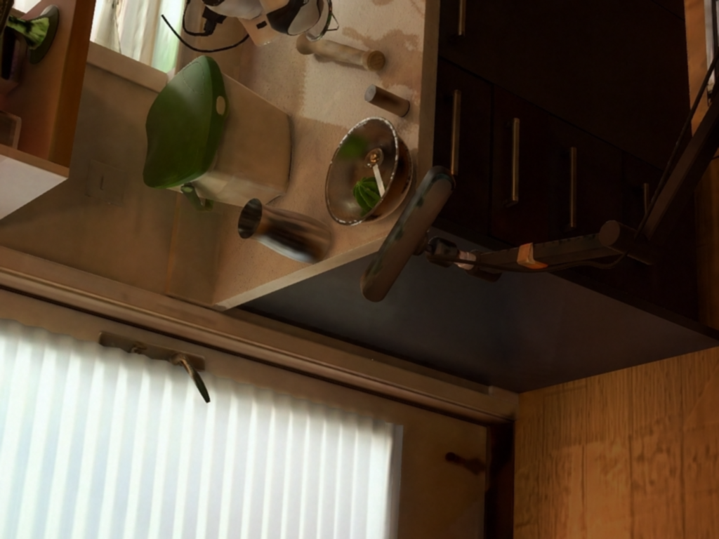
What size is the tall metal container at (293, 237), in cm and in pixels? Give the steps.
Real size ≈ 17.4 cm
Edge pixels: (239, 216), (329, 247)
Apparent size = √((329 − 239)² + (247 − 216)²) = 95 px
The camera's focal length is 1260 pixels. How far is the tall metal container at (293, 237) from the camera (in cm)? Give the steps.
Depth = focal length × real size / apparent size = 1260 × 17.4 / 95 = 230.8 cm
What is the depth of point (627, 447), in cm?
282.0
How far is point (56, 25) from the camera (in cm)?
223.1
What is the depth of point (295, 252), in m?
2.29
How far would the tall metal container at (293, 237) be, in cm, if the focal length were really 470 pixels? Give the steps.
Depth = focal length × real size / apparent size = 470 × 17.4 / 95 = 86.1 cm
